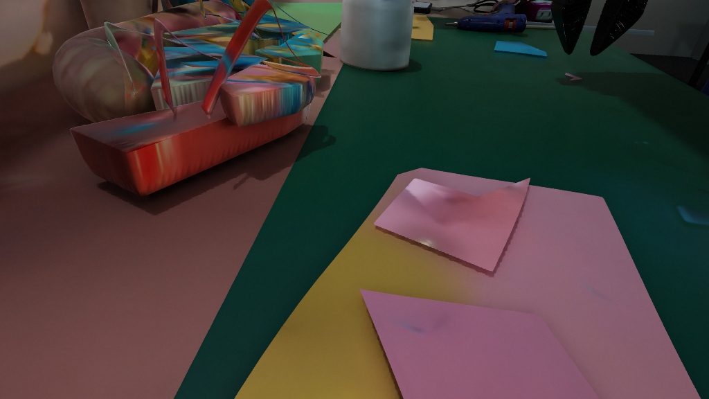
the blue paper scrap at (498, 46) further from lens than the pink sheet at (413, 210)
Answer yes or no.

yes

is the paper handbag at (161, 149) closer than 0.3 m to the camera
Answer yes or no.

yes

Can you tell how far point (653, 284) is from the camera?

0.19 m

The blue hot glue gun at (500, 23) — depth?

0.65 m

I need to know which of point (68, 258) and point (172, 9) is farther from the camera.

point (172, 9)

